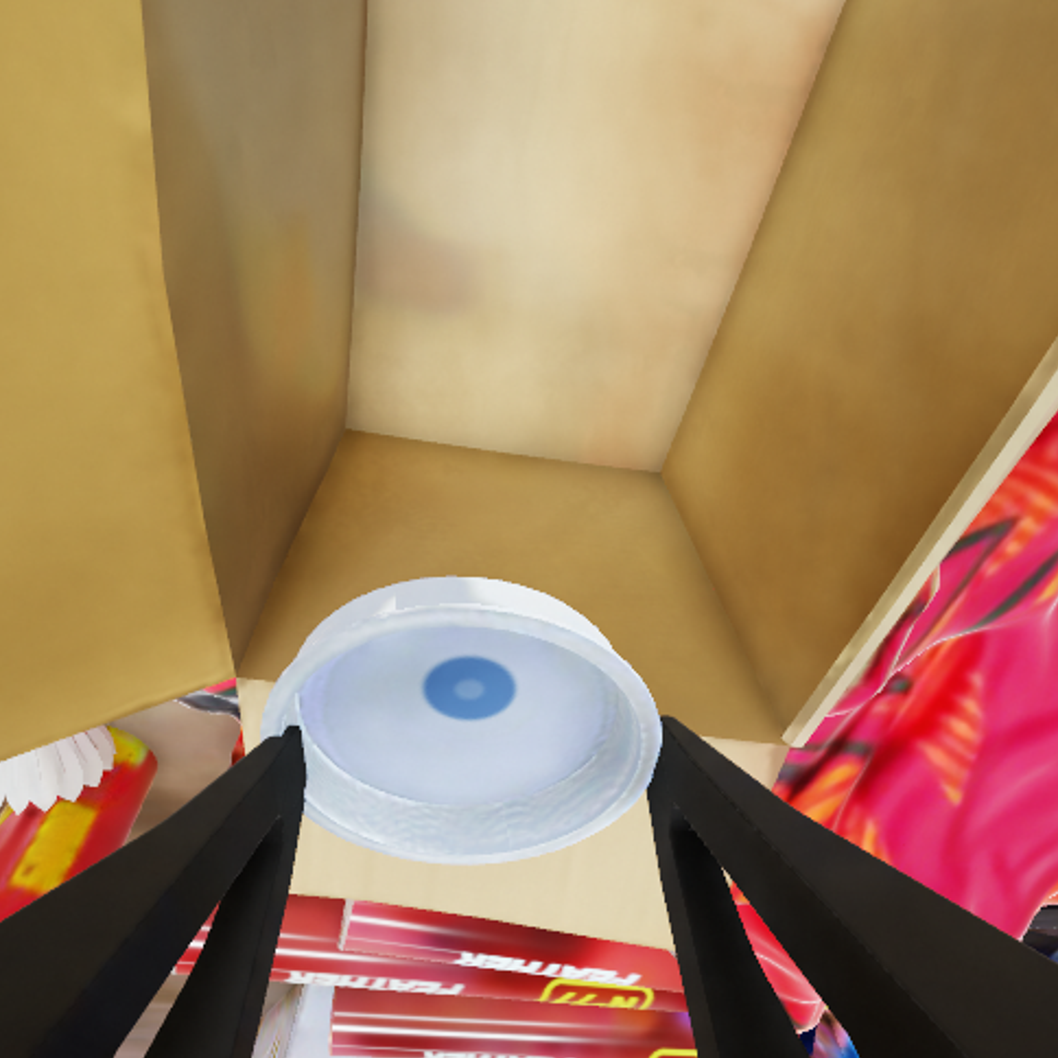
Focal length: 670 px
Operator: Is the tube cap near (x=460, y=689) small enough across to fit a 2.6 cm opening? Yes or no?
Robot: no
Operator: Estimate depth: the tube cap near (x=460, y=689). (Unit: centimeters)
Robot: 11.7 cm
